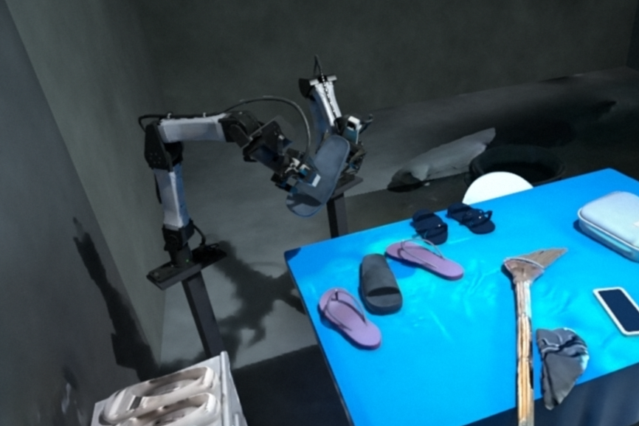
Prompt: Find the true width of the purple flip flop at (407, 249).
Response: 0.09 m

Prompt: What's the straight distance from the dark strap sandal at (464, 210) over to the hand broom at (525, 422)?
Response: 0.88 m

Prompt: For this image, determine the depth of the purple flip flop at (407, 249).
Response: 1.63 m

